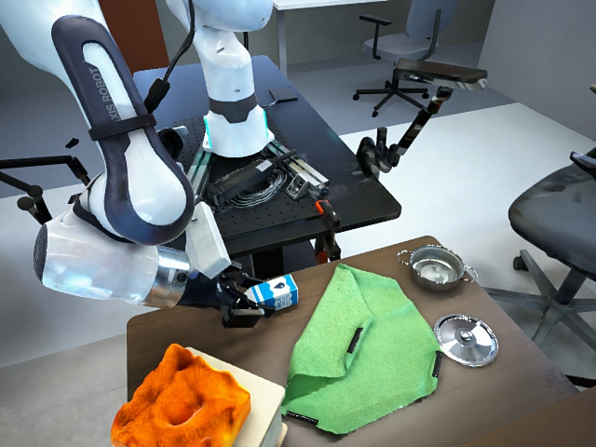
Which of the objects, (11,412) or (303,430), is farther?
(11,412)

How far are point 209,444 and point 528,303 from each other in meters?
1.406

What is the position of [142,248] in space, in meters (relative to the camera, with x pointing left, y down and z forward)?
(0.208, 0.033, 0.511)

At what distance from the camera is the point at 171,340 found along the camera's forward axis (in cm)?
63.8

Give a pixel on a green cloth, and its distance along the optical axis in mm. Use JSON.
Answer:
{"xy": [381, 338], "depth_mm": 630}

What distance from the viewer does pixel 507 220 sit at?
1.968 metres

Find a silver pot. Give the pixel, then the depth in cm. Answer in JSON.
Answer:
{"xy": [446, 271], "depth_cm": 73.9}

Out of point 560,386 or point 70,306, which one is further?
point 70,306

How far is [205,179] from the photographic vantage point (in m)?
0.921

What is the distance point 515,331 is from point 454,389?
16.4 cm

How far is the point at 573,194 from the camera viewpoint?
1.218m

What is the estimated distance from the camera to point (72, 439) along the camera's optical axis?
47.14 inches

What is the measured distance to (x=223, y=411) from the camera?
377 mm

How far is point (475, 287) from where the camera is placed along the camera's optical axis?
2.327 feet

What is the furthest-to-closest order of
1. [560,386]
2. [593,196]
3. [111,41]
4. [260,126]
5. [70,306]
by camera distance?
[70,306], [593,196], [260,126], [560,386], [111,41]

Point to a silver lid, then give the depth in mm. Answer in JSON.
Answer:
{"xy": [452, 331], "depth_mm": 635}

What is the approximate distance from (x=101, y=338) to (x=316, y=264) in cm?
88.5

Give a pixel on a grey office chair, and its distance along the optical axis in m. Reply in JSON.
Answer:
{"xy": [563, 199], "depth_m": 1.200}

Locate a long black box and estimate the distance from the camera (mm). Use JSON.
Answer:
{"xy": [259, 172], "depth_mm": 867}

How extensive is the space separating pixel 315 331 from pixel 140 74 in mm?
1422

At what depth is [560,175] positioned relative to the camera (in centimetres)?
132.3

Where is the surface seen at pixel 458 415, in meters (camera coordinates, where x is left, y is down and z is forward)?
(-0.225, 0.269, 0.534)
